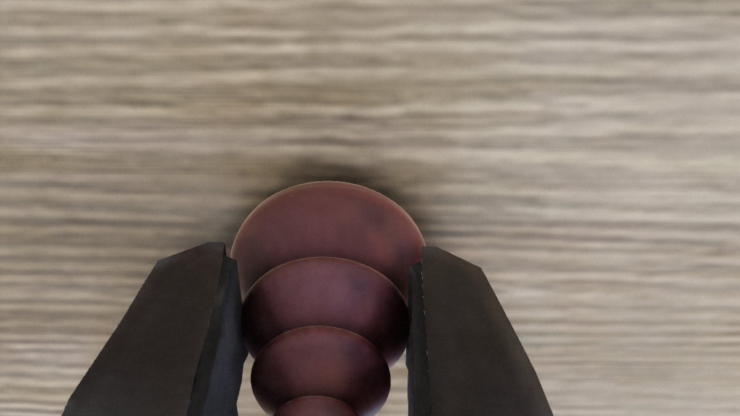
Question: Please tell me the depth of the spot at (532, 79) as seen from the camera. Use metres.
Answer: 0.131 m

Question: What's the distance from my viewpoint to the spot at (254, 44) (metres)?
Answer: 0.127 m

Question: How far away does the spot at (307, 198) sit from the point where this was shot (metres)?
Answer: 0.132 m

